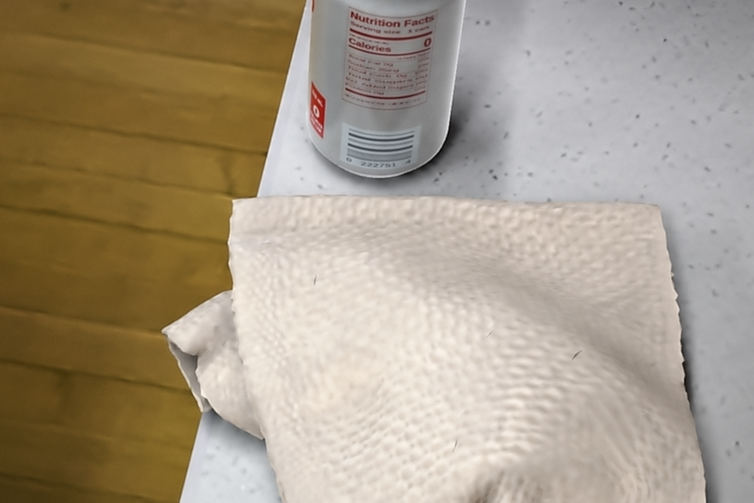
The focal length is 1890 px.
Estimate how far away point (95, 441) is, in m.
1.682
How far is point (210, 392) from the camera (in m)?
0.658
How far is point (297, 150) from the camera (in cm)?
76.1
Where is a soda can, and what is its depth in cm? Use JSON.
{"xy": [361, 81], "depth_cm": 70.5}
